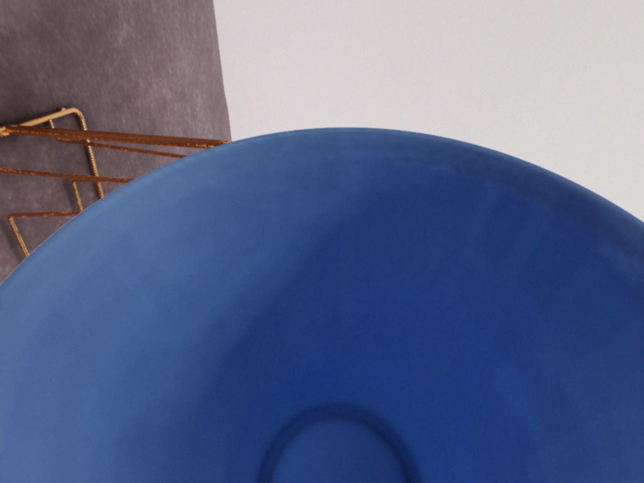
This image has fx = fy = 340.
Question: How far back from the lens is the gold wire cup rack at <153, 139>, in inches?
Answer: 9.0 inches

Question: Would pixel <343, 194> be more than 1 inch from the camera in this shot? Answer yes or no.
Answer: yes

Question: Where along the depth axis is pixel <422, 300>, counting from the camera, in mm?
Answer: 81 millimeters

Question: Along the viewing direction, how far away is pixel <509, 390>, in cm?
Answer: 6.5 centimeters

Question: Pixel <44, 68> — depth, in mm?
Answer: 263 millimeters

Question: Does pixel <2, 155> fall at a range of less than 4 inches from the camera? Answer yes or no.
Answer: no

